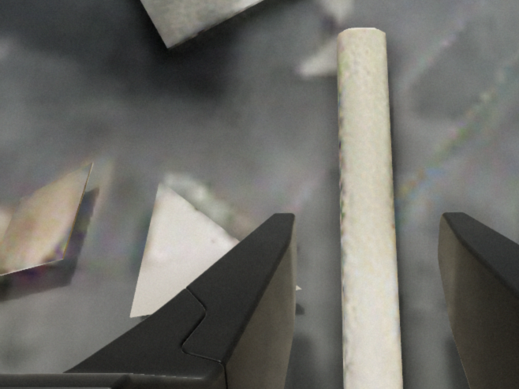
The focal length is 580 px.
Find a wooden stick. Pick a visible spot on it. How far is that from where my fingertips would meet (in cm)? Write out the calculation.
Where the fingertips would meet: at (366, 238), depth: about 11.1 cm
Wooden stick: at (362, 61), depth: about 12.7 cm
Forward = object depth - fingertip depth = 12.7 - 11.1 = 1.6 cm
Right of the fingertips: about 0.1 cm
Down from the fingertips: about -3.6 cm
Distance = sqrt(forward^2 + right^2 + down^2) = sqrt(1.6^2 + 0.1^2 + (-3.6)^2) = 3.9 cm
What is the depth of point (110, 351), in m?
0.062
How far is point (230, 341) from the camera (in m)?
0.064
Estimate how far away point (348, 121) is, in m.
0.123
